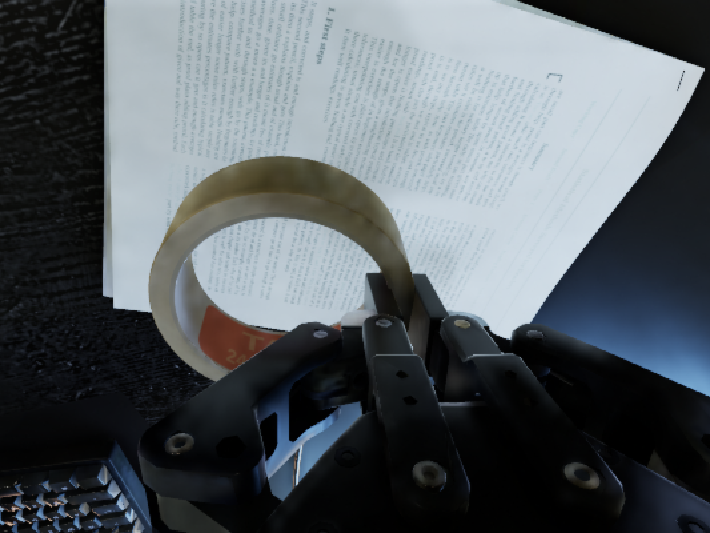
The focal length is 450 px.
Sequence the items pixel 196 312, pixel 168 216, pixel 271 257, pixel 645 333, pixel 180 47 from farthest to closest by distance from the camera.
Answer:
pixel 645 333, pixel 271 257, pixel 168 216, pixel 180 47, pixel 196 312

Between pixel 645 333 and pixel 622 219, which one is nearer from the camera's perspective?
pixel 622 219

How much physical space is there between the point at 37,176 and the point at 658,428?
284 millimetres

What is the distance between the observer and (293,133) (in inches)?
9.01

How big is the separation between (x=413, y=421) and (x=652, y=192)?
0.868ft

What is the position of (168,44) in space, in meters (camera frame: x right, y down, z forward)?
(-0.085, -0.100, 0.198)

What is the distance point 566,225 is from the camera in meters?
0.276

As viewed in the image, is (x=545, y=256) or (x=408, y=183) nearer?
(x=408, y=183)

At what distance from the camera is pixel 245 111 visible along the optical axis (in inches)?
8.64

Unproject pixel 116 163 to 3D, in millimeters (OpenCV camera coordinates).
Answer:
(-124, -54, 227)

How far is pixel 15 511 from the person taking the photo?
0.373 m

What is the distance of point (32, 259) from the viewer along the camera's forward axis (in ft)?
0.863

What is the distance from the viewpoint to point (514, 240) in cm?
28.0

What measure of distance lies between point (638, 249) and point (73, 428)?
0.449m

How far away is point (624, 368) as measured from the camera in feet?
0.372

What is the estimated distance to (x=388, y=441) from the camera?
0.081 m

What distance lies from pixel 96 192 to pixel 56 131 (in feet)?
0.118
